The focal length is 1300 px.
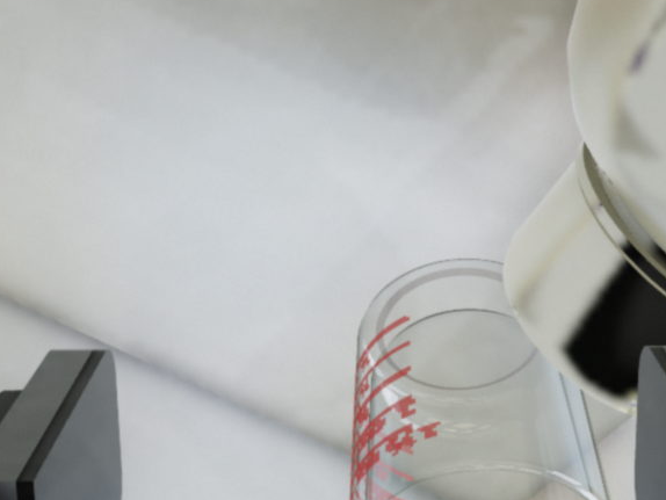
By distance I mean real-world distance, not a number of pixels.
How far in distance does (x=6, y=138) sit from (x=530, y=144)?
0.302 feet

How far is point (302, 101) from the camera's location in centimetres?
22.3

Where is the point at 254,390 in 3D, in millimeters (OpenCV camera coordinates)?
(-16, 29, 269)

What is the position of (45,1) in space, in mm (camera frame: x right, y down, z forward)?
(-47, -40, 210)

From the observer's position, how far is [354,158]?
230mm

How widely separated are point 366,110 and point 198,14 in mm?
33

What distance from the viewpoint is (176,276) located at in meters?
0.25

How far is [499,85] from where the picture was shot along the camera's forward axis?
0.722 ft

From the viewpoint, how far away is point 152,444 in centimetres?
25.0

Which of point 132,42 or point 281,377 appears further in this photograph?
point 281,377

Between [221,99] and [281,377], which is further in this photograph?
[281,377]

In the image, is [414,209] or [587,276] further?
[414,209]

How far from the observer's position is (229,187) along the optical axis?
235 millimetres

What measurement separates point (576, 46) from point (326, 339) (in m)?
0.10

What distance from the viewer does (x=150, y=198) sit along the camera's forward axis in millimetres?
237

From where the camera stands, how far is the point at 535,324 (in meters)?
0.19

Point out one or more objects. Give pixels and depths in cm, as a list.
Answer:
- clear measuring glass [490,471]: 25.2 cm

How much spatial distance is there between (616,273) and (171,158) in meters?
0.09
